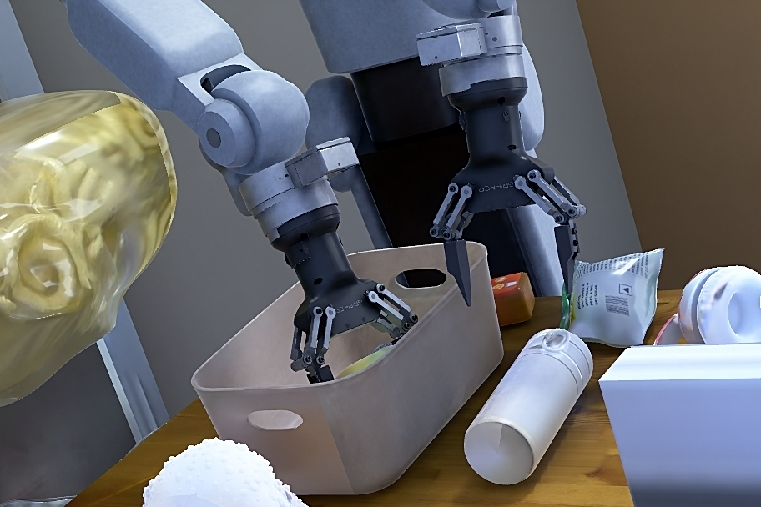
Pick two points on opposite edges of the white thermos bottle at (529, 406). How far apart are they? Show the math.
Real span ≈ 6.5 cm
Endpoints: (497, 385), (560, 427)
Apparent span = √((560 - 497)² + (427 - 385)²) = 76 px
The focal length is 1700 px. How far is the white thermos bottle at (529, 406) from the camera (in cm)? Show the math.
Depth = focal length · real span / apparent span = 1700 · 6.5 / 76 = 145.4 cm
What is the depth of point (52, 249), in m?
1.869
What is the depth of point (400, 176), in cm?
204.3
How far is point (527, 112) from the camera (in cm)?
198.4
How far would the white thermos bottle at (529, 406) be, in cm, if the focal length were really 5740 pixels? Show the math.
Depth = focal length · real span / apparent span = 5740 · 6.5 / 76 = 490.9 cm
